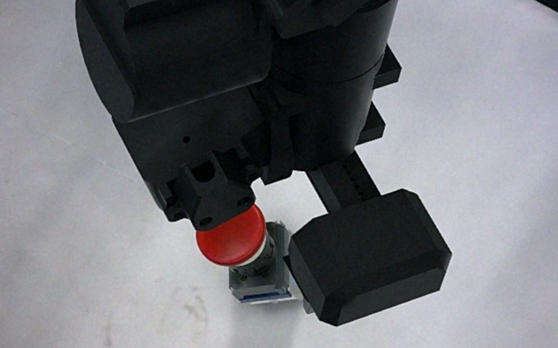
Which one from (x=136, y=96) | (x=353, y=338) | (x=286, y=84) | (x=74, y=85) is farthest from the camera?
(x=74, y=85)

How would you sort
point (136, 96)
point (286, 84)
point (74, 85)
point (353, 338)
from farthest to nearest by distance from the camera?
point (74, 85), point (353, 338), point (286, 84), point (136, 96)

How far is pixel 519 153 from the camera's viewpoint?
4.491 feet

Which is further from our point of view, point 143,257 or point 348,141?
point 143,257

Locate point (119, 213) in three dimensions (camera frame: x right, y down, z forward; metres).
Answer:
(-0.093, 0.023, 1.435)

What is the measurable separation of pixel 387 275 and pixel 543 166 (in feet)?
1.112

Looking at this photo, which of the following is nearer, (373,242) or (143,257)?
(373,242)

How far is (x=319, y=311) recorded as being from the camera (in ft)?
3.442

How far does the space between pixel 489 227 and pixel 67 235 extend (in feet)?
0.830

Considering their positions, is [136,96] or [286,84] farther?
[286,84]

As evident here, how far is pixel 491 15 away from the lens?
4.611ft

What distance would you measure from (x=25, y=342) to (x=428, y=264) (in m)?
0.435

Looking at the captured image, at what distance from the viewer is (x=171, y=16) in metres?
0.960

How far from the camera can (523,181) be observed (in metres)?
1.362

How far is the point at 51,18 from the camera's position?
1499mm

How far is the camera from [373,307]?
3.457 ft

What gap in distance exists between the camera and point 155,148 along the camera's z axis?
104.1 centimetres

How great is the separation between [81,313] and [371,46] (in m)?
0.456

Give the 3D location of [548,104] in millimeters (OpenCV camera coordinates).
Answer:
(150, -39, 1374)

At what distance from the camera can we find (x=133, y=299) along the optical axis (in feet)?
4.633

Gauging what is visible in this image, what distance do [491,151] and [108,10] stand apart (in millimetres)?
454

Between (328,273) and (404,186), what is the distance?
13.76 inches

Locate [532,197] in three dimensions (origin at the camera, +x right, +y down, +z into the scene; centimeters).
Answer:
(13.9, 1.3, 135.7)
